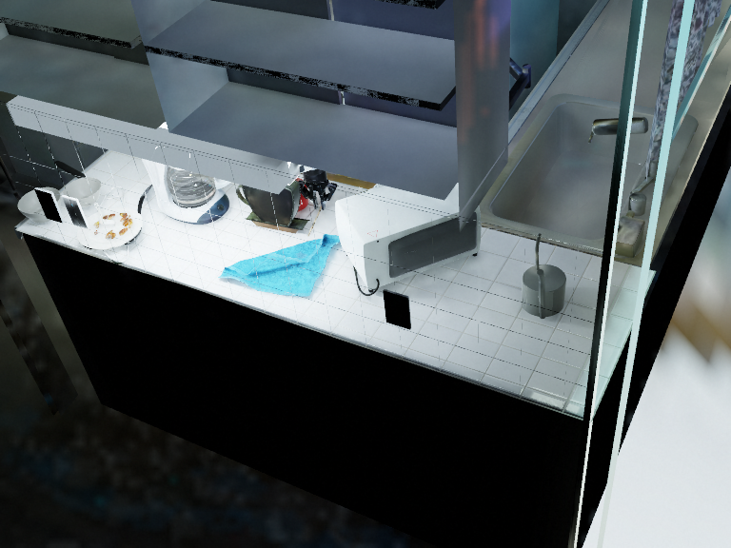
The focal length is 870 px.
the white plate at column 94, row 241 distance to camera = 2.80m
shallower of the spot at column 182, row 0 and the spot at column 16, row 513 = the spot at column 182, row 0
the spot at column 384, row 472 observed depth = 2.79m
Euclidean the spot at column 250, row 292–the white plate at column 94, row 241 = 0.60m
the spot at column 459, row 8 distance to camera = 1.61m
